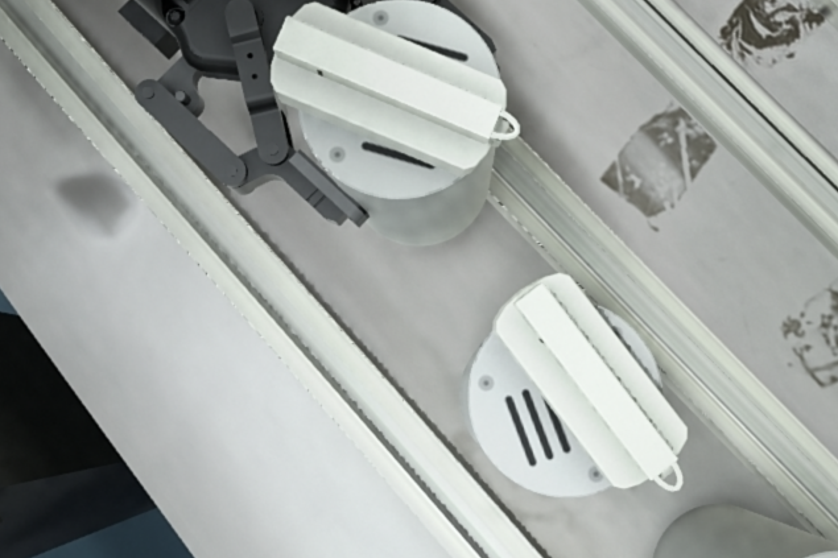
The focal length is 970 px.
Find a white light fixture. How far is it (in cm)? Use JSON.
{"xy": [547, 352], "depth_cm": 34.9}
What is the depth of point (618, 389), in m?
0.337
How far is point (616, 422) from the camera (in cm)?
33.6
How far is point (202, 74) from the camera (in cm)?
41.3
